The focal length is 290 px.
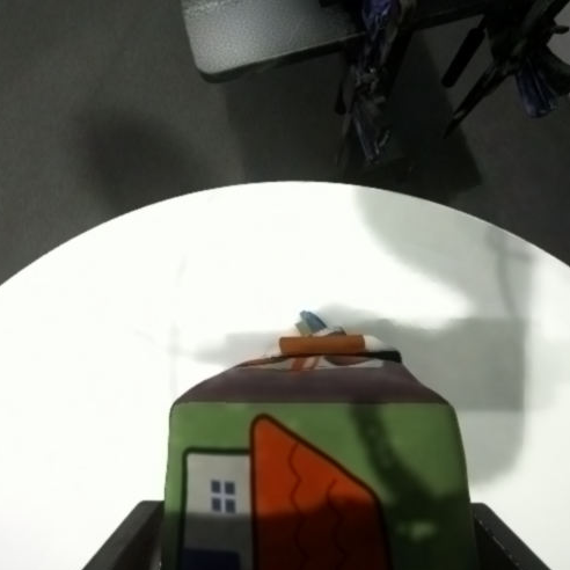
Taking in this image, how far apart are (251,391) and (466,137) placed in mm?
1363

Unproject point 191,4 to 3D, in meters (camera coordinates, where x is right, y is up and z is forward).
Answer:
(-0.102, 0.315, 0.309)

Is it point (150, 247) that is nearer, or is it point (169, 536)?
point (169, 536)

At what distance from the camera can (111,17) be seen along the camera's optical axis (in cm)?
124.8

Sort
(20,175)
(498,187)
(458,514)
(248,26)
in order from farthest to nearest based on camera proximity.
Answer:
(20,175) → (498,187) → (248,26) → (458,514)

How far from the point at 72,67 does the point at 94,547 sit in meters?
1.676

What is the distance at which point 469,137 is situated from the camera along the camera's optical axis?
1055 mm

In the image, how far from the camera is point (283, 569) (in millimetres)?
70

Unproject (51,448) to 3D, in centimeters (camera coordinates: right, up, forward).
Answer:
(-23.7, -16.6, 32.2)

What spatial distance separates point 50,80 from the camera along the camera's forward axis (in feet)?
4.067

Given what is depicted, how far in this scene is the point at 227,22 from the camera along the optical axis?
0.303 metres

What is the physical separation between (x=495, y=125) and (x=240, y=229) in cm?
127.7

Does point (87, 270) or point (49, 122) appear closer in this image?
point (87, 270)

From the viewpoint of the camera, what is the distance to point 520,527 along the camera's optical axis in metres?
0.275

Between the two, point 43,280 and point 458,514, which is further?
point 43,280

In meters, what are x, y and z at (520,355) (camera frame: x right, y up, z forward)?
(0.245, -0.071, 0.288)

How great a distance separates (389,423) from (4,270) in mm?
1548

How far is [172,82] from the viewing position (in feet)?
3.903

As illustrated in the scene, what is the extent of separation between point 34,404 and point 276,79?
1.305m

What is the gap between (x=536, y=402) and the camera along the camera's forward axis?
0.282 meters

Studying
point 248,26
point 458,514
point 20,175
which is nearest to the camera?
point 458,514

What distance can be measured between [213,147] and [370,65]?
945 mm

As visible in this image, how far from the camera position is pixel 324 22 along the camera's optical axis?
0.963 ft
